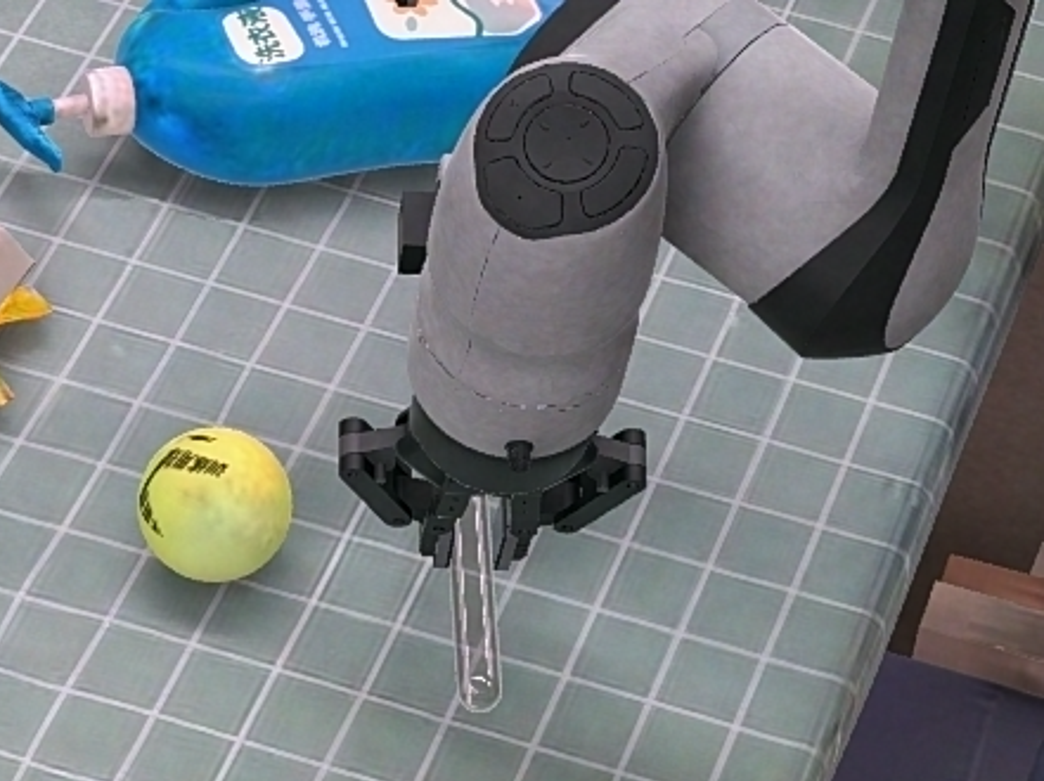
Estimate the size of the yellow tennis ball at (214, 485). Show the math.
Real size ≈ 6.6 cm
Opposite edges: (214, 428), (214, 581)
Apparent size = 581 − 428 = 153 px
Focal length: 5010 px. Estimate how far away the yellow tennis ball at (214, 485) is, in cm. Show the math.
Distance from the camera = focal length × real size ÷ apparent size = 5010 × 6.6 ÷ 153 = 216.1 cm
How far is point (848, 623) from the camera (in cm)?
219.4
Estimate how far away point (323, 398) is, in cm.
227.9
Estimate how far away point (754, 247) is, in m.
1.915
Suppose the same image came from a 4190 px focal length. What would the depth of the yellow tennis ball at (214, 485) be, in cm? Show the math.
Distance from the camera = focal length × real size ÷ apparent size = 4190 × 6.6 ÷ 153 = 180.7 cm
